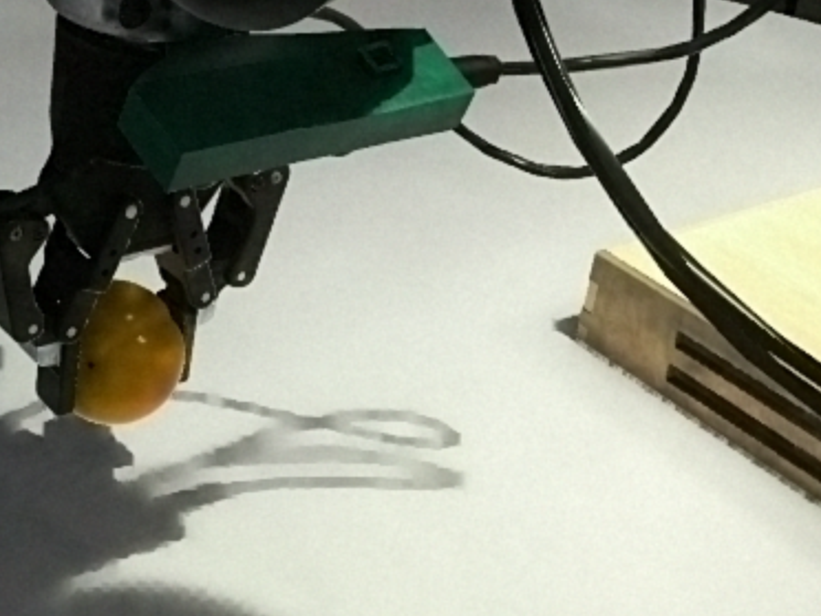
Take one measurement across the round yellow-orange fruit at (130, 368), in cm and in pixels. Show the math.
True size ≈ 5.8 cm
Opposite edges: (125, 423), (138, 284)
Size in pixels = √((138 - 125)² + (423 - 284)²) = 140 px
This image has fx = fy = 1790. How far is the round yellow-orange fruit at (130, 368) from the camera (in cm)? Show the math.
Depth = focal length · true size / size in pixels = 1790 · 5.8 / 140 = 74.2 cm
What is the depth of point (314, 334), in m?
0.944
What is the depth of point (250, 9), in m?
0.516
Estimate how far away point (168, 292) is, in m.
0.765
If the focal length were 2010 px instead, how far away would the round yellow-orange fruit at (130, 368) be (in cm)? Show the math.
Depth = focal length · true size / size in pixels = 2010 · 5.8 / 140 = 83.3 cm
